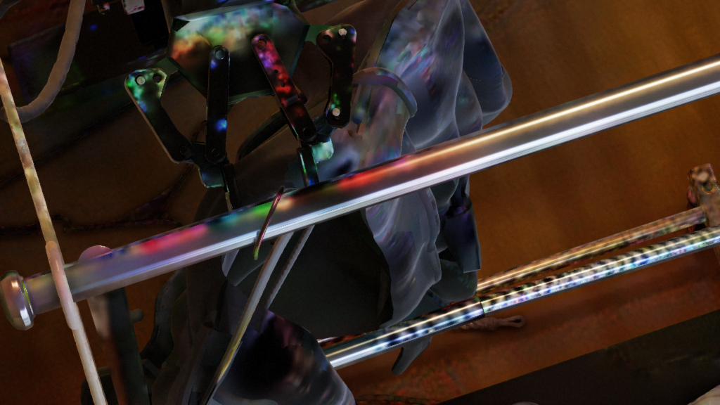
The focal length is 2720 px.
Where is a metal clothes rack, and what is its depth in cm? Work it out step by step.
Position in the image: (665, 84)
Opposite edges: (484, 128), (496, 165)
Span in the image = √((496 − 484)² + (165 − 128)²) = 39 px
True span ≈ 2.2 cm
Depth = focal length × true span / span in the image = 2720 × 2.2 / 39 = 153.4 cm
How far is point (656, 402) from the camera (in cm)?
272.8
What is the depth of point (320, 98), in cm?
168.6
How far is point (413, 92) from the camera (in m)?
1.75
